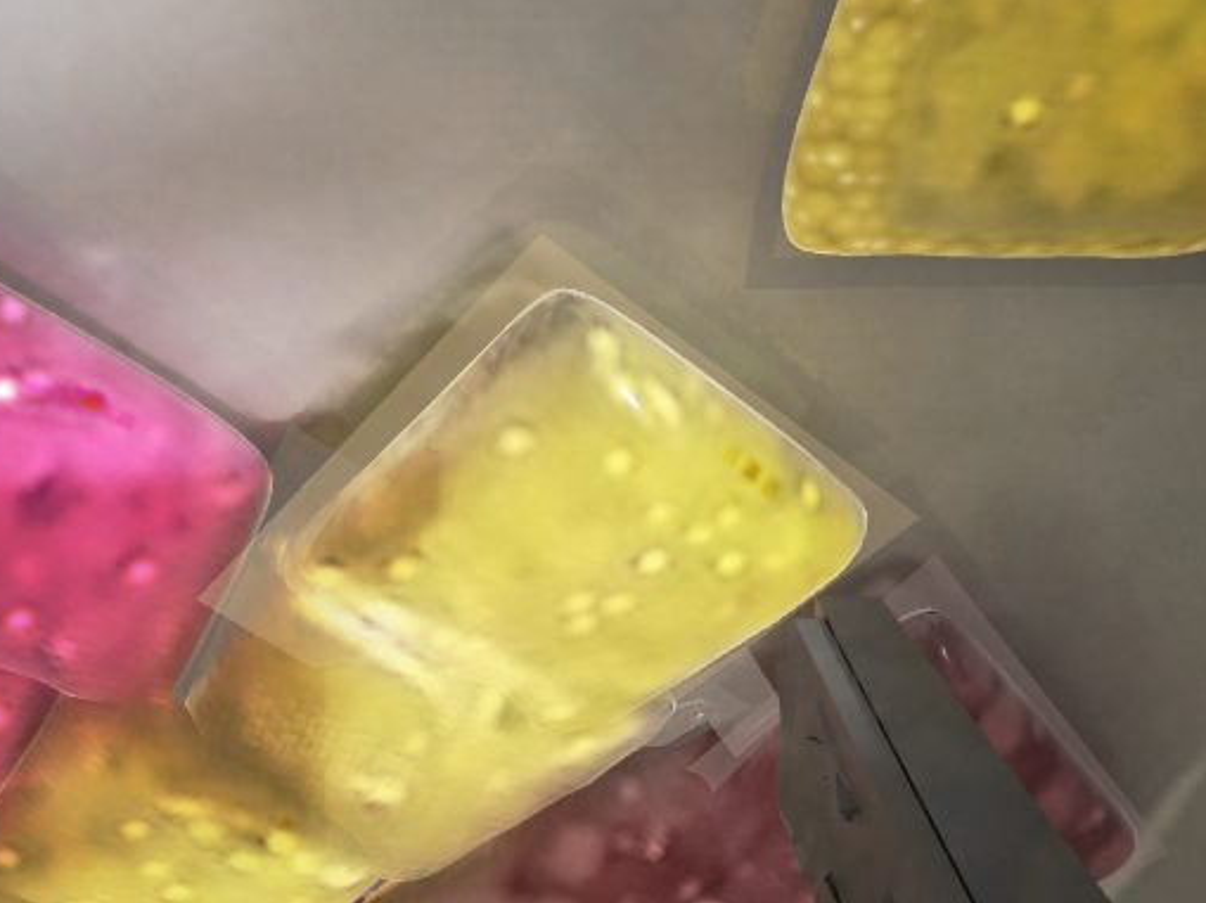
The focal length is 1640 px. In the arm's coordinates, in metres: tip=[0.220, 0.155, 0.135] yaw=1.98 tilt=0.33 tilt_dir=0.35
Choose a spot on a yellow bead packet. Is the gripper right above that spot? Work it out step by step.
Yellow bead packet: pixel (958, 55)
Where the gripper would land: (359, 197)
Gap right in the picture ≈ 0.052 m
Gap up in the picture ≈ 0.024 m
Picture right, in the arm's axes = (cos(yaw), sin(yaw)) = (cos(1.98), sin(1.98)) = (-0.398, 0.917)
Picture up, in the arm's axes = (-sin(yaw), cos(yaw)) = (-0.917, -0.398)
Move = gap right × picture right + gap up × picture up = 0.052 × (-0.398, 0.917) + 0.024 × (-0.917, -0.398) = (-0.043, 0.038) m
Goal = tip + move = (0.220, 0.155) + (-0.043, 0.038) = (0.177, 0.193) m
Length of the move = √((-0.043)² + 0.038²) = 0.057 m
Lined up (within 0.02 m)? 0.057 ≥ 0.02, so no
